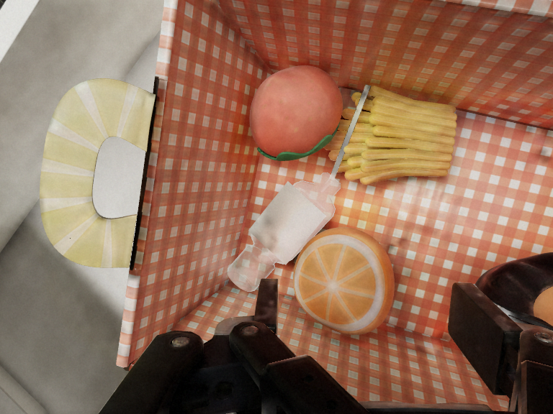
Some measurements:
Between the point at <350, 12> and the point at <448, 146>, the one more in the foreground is the point at <350, 12>.
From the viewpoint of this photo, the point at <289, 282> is 26 centimetres away.
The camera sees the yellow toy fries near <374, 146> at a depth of 23 centimetres.
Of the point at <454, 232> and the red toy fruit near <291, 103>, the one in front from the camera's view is the red toy fruit near <291, 103>.
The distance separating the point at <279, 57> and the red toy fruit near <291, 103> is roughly 4 centimetres.
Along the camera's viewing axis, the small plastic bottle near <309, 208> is 23 centimetres out.
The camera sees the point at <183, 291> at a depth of 21 centimetres.
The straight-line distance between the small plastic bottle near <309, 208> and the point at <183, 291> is 8 centimetres.
